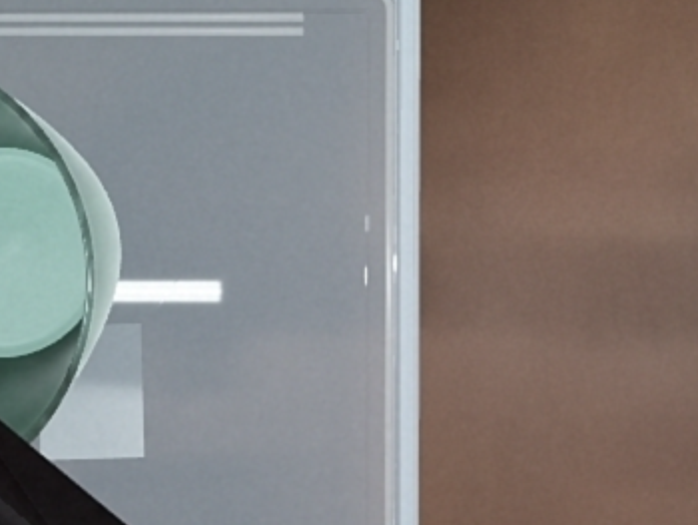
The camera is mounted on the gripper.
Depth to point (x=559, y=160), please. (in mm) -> About 211 millimetres
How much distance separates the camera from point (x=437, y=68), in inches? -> About 8.3 inches
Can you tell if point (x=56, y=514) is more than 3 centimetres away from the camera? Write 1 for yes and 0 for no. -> 1
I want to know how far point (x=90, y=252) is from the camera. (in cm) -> About 14.5 centimetres
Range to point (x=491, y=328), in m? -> About 0.228 metres
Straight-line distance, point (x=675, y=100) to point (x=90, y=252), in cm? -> About 22.3 centimetres
